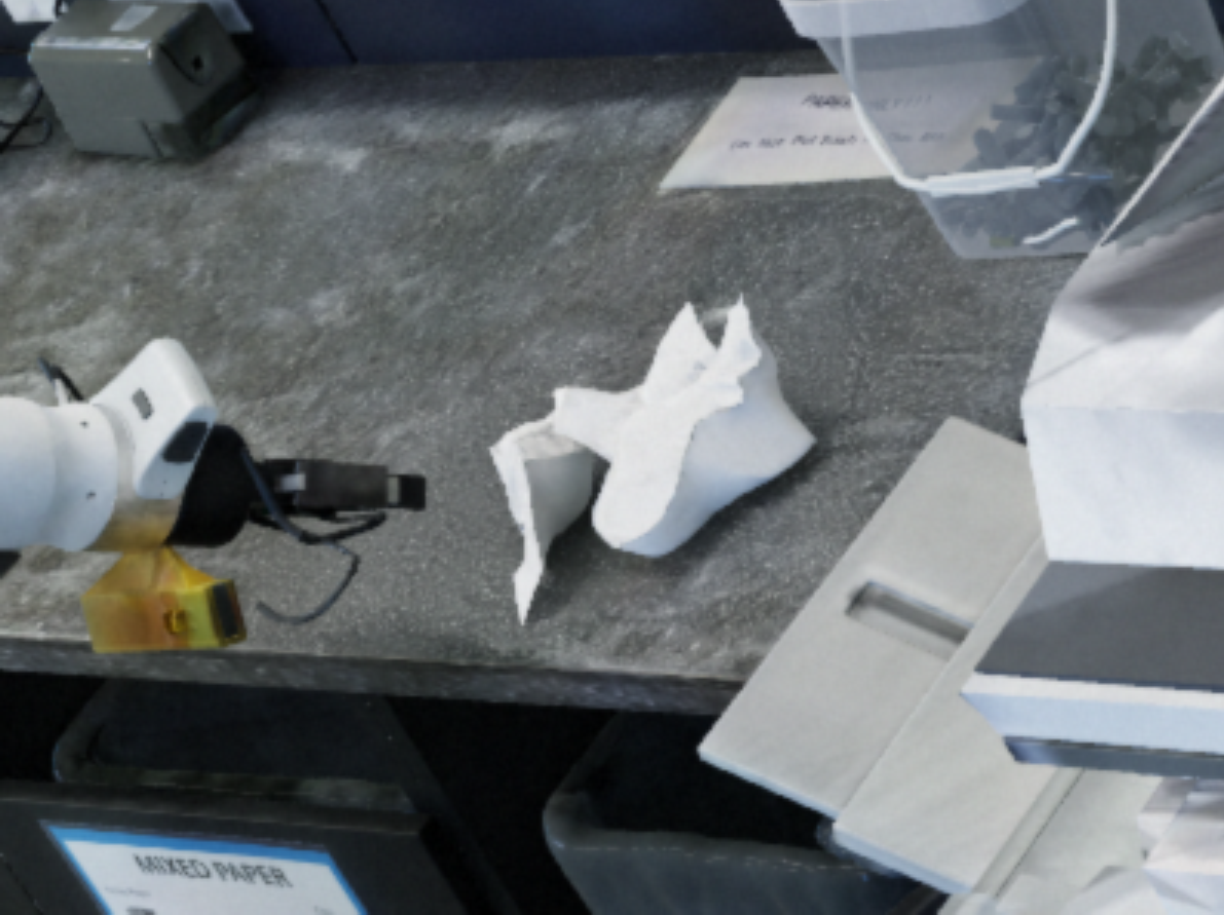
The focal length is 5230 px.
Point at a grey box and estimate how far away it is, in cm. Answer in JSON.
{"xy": [168, 78], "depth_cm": 396.0}
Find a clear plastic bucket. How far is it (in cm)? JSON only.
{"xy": [1096, 41], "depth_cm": 332.5}
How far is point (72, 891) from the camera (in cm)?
376.0
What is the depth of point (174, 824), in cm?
362.1
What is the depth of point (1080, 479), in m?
2.703
